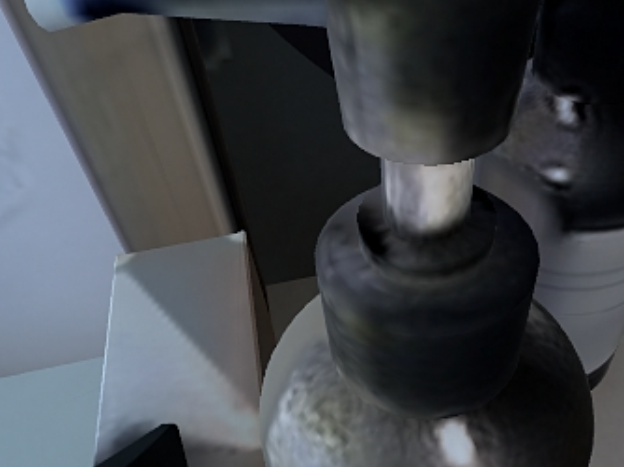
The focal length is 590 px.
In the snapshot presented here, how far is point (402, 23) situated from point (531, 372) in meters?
0.061

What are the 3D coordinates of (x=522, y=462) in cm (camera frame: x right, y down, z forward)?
(3.1, 3.3, 8.0)

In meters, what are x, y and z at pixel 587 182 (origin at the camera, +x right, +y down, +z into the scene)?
(0.066, -0.012, 0.133)

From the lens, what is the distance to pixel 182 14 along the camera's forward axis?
58mm

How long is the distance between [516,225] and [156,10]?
0.165 feet

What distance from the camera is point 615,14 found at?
0.397 ft

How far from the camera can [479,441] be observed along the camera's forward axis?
80mm

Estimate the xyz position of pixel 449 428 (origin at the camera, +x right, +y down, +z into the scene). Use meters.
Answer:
(0.020, 0.028, 0.082)

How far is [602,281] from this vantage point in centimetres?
15.3

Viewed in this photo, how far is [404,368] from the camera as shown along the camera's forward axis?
7.3cm

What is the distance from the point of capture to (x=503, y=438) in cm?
8.1

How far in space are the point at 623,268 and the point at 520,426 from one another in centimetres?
9.0

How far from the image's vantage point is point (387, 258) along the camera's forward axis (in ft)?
0.231

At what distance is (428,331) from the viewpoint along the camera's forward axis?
6.8 cm

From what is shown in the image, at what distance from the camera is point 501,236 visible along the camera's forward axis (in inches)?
2.99
